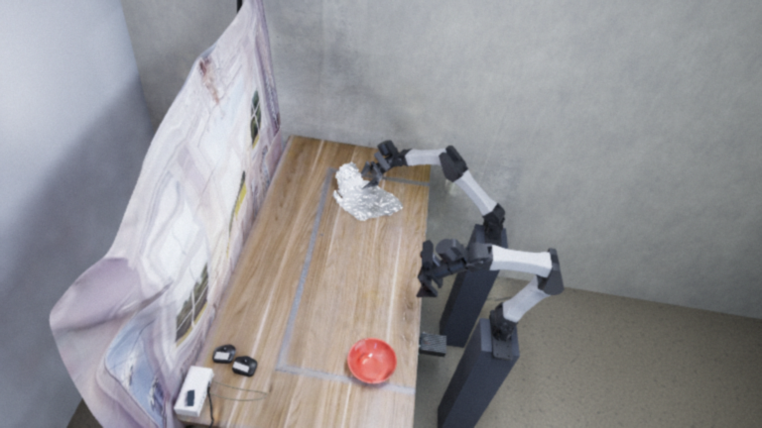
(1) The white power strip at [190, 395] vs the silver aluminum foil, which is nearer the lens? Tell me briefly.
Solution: The white power strip is nearer.
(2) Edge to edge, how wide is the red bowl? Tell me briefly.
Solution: Looks like 17 cm.
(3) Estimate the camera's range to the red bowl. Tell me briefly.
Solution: Roughly 172 cm.
